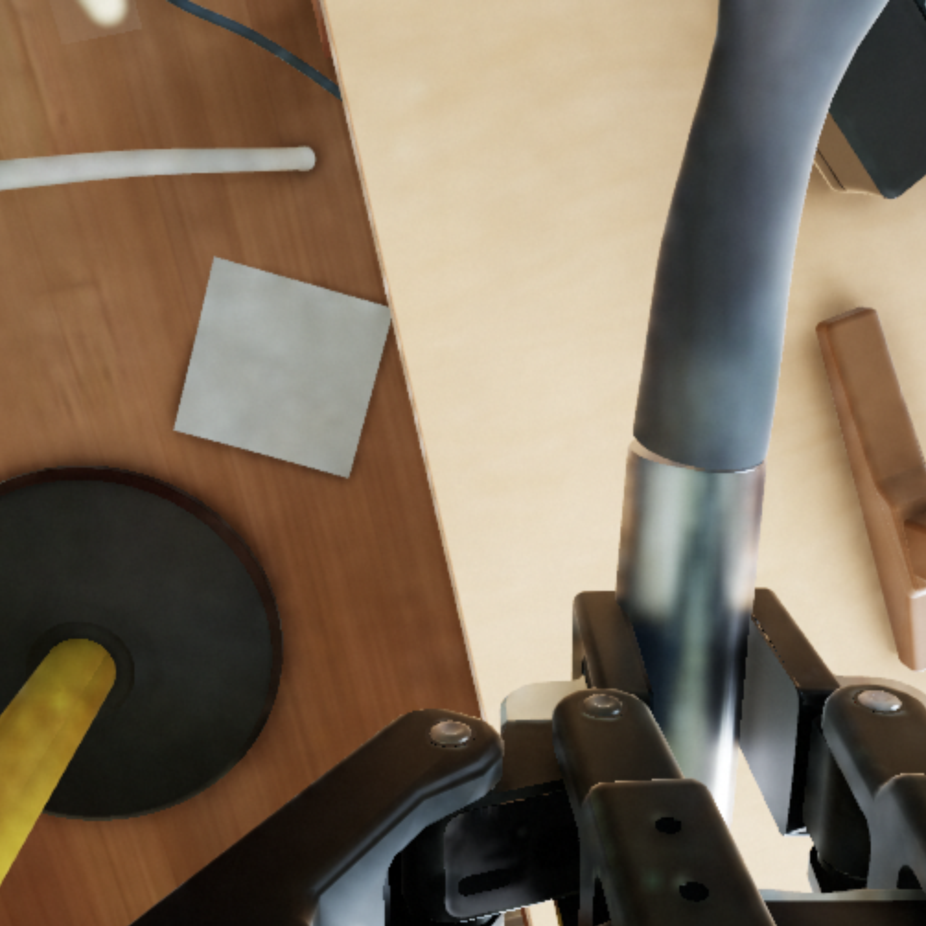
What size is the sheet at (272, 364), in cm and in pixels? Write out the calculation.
True size: about 16.4 cm
Opposite edges: (195, 343), (371, 392)
Apparent size = sqrt((371 - 195)^2 + (392 - 343)^2) = 183 px
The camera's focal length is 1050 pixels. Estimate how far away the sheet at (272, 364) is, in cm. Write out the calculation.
Depth = focal length * true size / apparent size = 1050 * 16.4 / 183 = 94.1 cm
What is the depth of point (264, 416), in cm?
96.3
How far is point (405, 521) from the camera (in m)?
1.016
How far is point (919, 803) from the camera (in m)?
0.097
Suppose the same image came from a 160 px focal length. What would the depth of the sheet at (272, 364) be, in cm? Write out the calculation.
Depth = focal length * true size / apparent size = 160 * 16.4 / 183 = 14.3 cm
